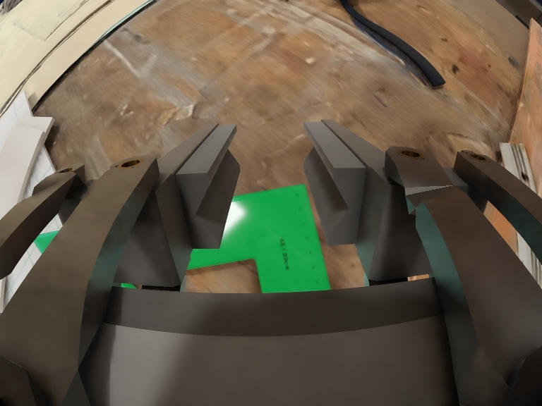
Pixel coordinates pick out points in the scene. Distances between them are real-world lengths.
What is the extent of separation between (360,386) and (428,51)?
0.320 meters

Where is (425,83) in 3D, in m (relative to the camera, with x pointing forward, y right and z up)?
(0.210, 0.151, 0.117)

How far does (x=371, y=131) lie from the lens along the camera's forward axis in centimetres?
19.7

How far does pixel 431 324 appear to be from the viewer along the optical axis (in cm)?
1.9

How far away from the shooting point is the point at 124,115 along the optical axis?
0.209 m

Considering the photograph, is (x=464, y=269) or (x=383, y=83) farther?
(x=383, y=83)

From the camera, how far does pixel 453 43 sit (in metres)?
0.227

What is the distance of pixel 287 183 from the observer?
0.188m

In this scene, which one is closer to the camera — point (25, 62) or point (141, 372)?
point (141, 372)

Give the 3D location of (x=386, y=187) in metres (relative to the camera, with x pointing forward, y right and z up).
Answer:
(0.046, 0.021, 0.003)

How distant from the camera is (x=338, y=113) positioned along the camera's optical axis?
202 millimetres

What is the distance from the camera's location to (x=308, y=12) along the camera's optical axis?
235 millimetres

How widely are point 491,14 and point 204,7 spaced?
46.3 cm

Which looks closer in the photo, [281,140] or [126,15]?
[281,140]

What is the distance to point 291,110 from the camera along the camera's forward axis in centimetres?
20.3

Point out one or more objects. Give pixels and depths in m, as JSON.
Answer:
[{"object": "white strip", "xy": [36, 123], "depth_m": 0.198}]

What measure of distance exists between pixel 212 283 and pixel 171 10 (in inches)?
12.20
